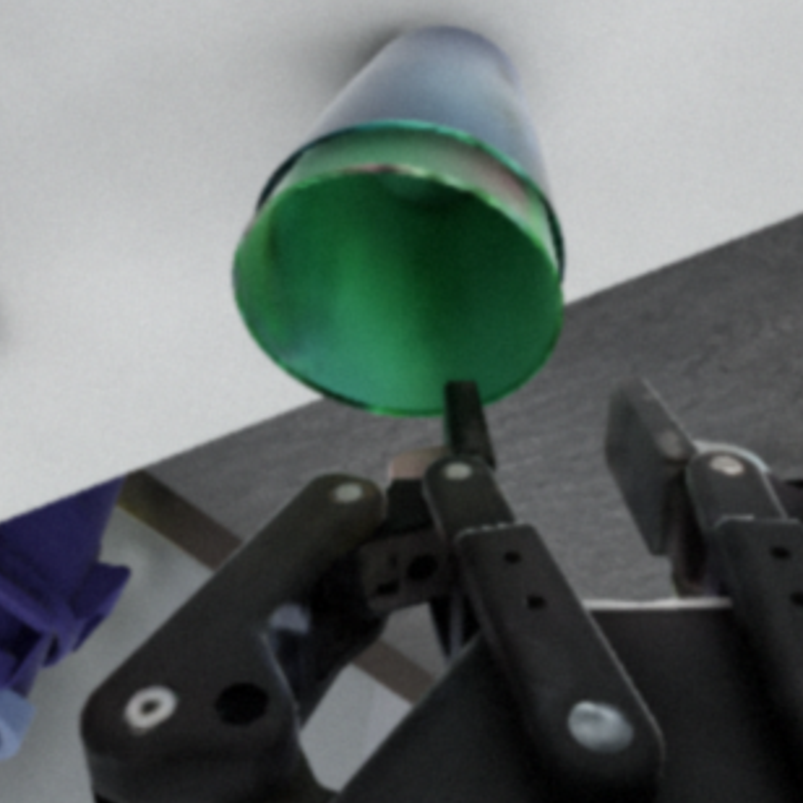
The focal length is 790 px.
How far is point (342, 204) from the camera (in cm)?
24.0
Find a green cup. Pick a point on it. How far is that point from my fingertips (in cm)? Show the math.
Where the fingertips would meet: pixel (541, 418), depth ≈ 17.6 cm
Green cup: pixel (353, 303), depth ≈ 23.2 cm
Forward = object depth - fingertip depth = 23.2 - 17.6 = 5.6 cm
Right of the fingertips ≈ -4.4 cm
Down from the fingertips ≈ -3.1 cm
Distance = √(forward² + right² + down²) = √(5.6² + (-4.4)² + (-3.1)²) = 7.8 cm
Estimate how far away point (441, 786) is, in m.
0.079
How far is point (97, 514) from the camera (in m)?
1.261
